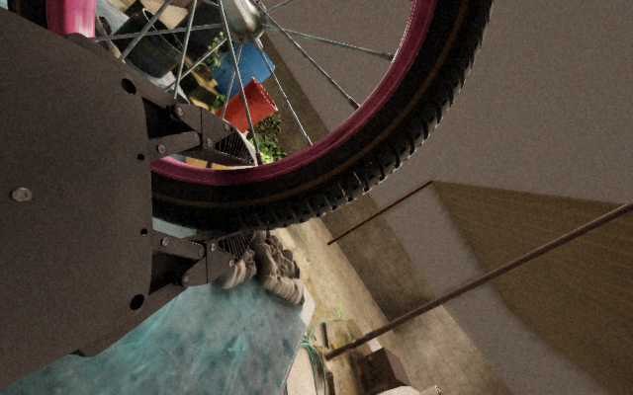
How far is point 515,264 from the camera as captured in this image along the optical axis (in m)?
1.387

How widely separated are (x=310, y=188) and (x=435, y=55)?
0.118 meters

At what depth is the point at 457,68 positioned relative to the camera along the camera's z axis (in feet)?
0.438

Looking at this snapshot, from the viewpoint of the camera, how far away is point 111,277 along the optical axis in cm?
5.7

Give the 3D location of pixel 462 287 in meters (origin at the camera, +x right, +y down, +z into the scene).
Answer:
(1.035, 0.642, 1.451)

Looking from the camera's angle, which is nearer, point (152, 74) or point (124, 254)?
point (124, 254)

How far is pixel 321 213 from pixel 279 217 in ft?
0.105

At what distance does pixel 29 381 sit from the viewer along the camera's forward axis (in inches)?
4.58

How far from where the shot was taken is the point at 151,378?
0.159m

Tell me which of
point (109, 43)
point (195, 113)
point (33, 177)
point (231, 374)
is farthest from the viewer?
point (109, 43)

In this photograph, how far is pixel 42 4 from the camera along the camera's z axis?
0.175m

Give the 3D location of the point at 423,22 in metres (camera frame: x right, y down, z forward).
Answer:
(0.073, -0.120, 0.140)

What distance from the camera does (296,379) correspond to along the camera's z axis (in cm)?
120.5

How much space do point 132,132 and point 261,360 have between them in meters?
0.288

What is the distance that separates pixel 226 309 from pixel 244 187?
18.4 cm

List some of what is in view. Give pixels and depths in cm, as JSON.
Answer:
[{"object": "pink rimmed bicycle wheel", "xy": [367, 161], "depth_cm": 13.8}]

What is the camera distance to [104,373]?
14.1cm

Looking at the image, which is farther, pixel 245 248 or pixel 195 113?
pixel 245 248
